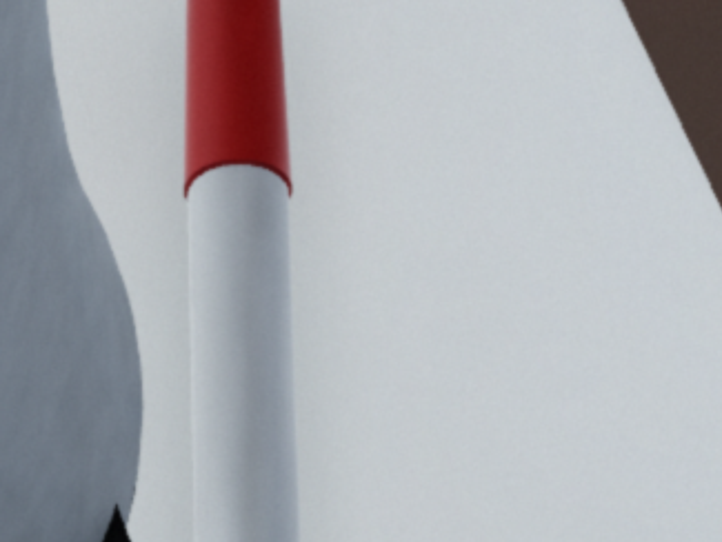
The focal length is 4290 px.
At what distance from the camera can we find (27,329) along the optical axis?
1.535 feet

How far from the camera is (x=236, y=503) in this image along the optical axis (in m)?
0.707

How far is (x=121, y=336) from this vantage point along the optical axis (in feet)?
1.692

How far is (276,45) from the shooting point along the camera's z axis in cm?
76.4

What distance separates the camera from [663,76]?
5.339 feet

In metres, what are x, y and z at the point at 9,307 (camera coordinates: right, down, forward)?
(-0.037, 0.004, 0.459)

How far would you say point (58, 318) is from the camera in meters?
0.480

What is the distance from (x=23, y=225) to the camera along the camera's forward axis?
0.457 metres

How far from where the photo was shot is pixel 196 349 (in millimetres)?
728

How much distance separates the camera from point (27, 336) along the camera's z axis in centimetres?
46.8
